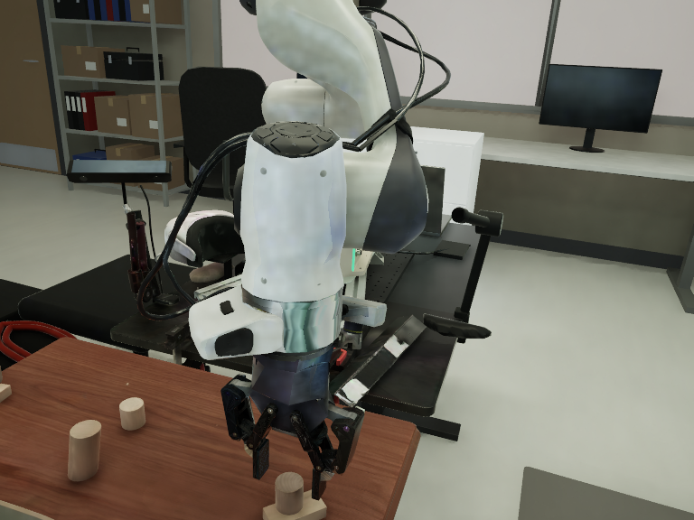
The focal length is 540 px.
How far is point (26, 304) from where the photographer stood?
1586 mm

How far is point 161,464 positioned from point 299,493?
18.7cm

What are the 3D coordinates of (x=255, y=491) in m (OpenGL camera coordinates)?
(-0.101, -0.255, -0.592)

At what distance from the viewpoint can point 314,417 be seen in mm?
495

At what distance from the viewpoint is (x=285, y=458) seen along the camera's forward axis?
643mm

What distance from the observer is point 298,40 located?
56.8 cm

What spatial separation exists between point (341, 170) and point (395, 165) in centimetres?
9.5

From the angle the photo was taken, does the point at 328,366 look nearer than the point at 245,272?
No

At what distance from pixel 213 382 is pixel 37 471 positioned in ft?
0.797

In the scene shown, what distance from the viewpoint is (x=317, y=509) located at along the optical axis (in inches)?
21.80

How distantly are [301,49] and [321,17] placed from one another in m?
0.039

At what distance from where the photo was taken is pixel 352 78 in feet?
1.890

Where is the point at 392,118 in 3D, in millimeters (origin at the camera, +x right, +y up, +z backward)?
(44, 135, -514)

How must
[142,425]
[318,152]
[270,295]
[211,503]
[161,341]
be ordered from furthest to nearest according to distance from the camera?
[161,341] → [142,425] → [211,503] → [270,295] → [318,152]

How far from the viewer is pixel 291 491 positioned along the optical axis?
21.08 inches

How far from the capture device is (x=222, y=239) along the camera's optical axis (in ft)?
3.778

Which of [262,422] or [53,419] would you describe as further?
[53,419]
